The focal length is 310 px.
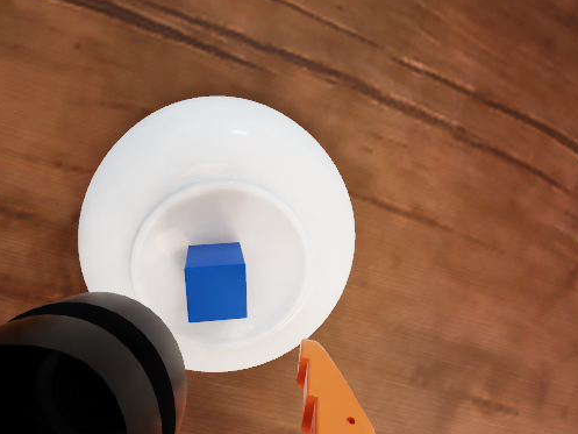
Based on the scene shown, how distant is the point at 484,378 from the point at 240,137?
242 mm

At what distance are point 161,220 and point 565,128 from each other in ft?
0.747

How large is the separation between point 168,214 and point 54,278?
0.103 metres

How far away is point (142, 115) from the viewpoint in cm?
13.9

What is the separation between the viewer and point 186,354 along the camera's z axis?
126mm

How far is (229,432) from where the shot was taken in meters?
0.208

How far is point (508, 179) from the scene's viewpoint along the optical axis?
0.202m

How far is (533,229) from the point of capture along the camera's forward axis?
21.7 cm

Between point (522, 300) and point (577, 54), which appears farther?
point (522, 300)

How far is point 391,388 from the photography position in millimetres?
229

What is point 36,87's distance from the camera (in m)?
0.123

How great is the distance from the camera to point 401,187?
0.187 metres

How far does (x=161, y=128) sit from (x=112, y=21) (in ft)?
0.229

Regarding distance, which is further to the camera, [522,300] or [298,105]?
[522,300]

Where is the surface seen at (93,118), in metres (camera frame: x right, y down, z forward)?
(-0.097, -0.049, 0.133)

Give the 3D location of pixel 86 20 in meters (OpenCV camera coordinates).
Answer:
(-0.094, -0.091, 0.121)

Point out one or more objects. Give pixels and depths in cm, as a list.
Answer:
- blue cube (208, 279): 9.4 cm

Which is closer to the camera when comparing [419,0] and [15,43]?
[15,43]
